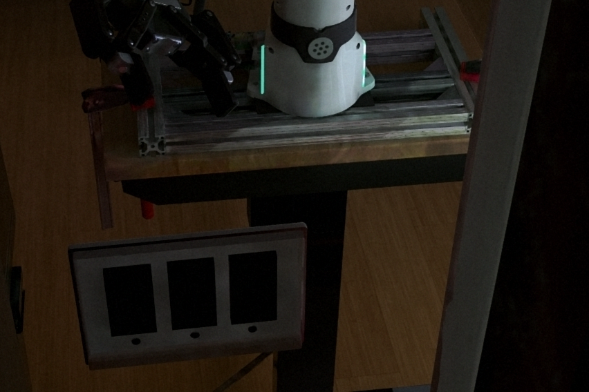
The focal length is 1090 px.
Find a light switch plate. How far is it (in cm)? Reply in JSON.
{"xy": [228, 306], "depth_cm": 82.8}
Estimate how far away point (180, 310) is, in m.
0.81
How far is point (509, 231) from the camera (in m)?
0.79
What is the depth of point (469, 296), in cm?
86.8
